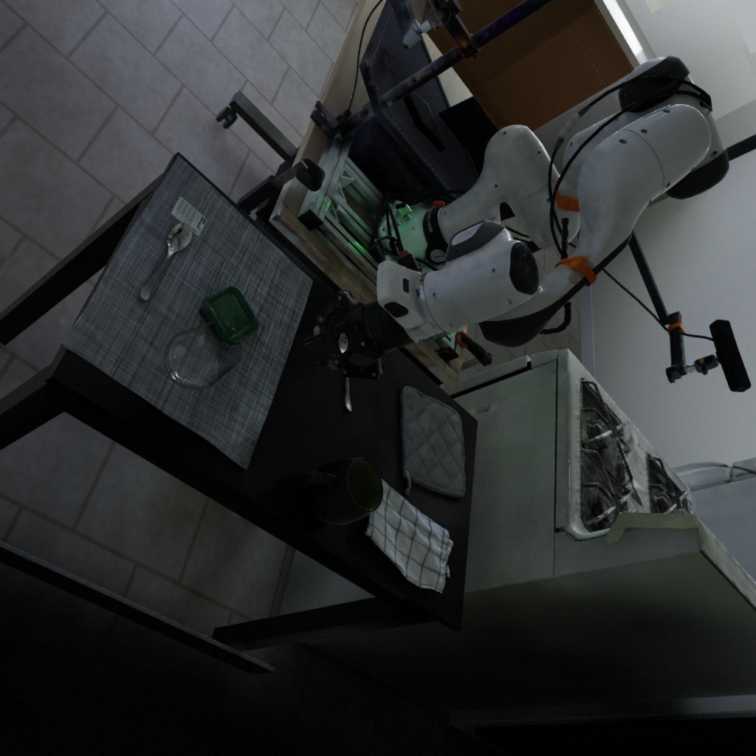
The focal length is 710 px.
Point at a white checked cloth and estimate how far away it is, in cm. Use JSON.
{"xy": [421, 548], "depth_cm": 133.4}
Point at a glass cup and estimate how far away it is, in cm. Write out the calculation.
Position in the image: (214, 343)
Endpoints: (166, 369), (242, 344)
Size in the image = sqrt((242 - 166)**2 + (369 - 344)**2) = 80 px
True size ~ 11.3 cm
Distance from the camera = focal length * true size / size in the image = 710 * 11.3 / 80 = 100.3 cm
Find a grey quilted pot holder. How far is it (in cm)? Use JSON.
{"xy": [428, 458], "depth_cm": 147.2}
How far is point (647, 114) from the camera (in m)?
1.040
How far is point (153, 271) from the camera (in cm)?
109.4
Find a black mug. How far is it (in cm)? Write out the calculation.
Position in the image: (355, 483)
Endpoints: (307, 508), (378, 473)
Size in the image = sqrt((378 - 307)**2 + (508 - 473)**2) = 79 px
True size ~ 12.9 cm
Distance from the camera = focal length * true size / size in the image = 710 * 12.9 / 79 = 115.9 cm
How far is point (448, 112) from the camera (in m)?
1.755
